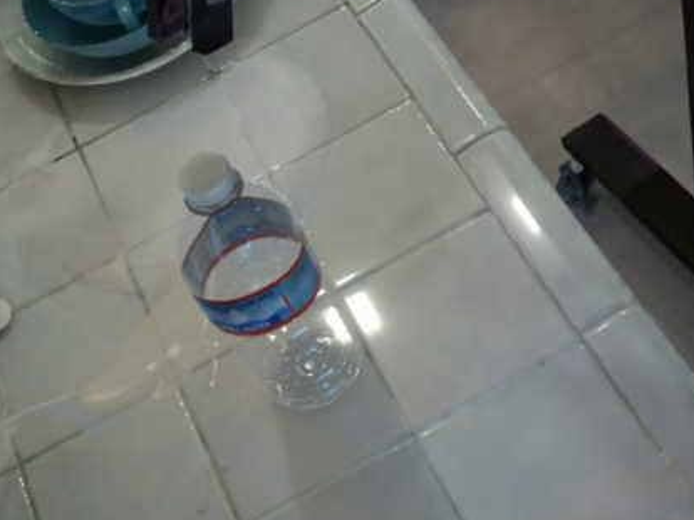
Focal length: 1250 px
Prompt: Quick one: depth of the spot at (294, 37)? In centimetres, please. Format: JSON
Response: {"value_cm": 91.6}

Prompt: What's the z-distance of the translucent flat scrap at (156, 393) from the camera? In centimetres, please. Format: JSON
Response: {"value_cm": 77.5}

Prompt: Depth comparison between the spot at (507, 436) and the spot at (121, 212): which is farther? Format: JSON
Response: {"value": "spot at (121, 212)"}

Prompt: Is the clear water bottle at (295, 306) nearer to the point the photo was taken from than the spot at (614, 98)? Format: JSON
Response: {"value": true}

